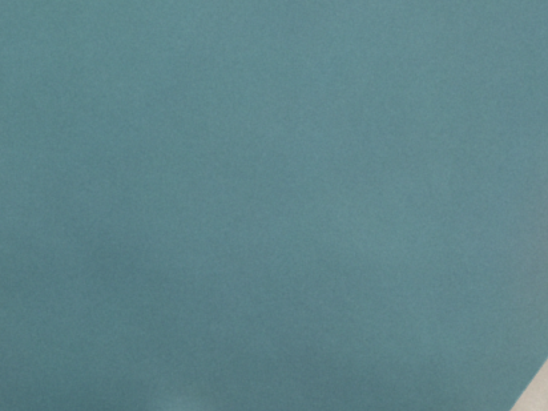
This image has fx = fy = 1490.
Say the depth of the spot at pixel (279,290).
Around 7.3 centimeters.
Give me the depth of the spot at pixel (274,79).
The depth is 6.7 centimeters.
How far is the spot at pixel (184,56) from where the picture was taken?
6.6 centimeters.
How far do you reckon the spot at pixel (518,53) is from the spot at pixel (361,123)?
Roughly 0.7 centimeters in a straight line.
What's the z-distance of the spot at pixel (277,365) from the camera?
It's roughly 7.6 centimeters from the lens.
